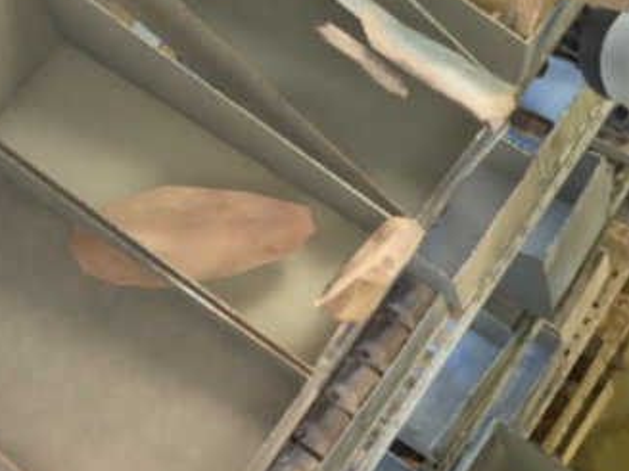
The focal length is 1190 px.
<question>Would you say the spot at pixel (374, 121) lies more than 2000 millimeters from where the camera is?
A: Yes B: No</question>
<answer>B</answer>
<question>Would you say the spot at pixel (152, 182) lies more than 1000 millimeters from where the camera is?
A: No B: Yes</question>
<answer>A</answer>
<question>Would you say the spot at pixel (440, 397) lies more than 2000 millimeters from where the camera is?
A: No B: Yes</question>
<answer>A</answer>
